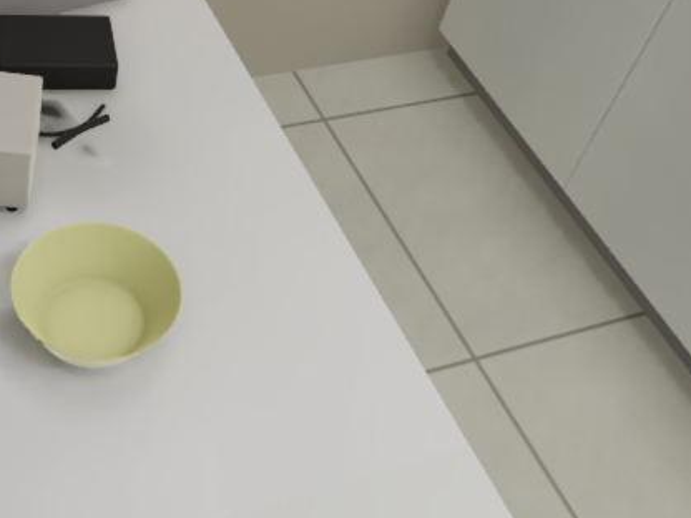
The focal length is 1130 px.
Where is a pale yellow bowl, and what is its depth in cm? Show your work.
Pixel: (85, 293)
Endpoints: (25, 326), (166, 255)
Apparent size = √((166 - 25)² + (326 - 255)²) = 158 px
Physical size ≈ 13.4 cm
Depth = focal length · physical size / apparent size = 1130 · 13.4 / 158 = 95.8 cm
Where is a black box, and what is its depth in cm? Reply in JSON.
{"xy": [78, 58], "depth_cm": 112.1}
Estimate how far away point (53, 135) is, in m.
1.09
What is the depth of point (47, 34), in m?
1.14
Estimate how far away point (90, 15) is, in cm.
117.0
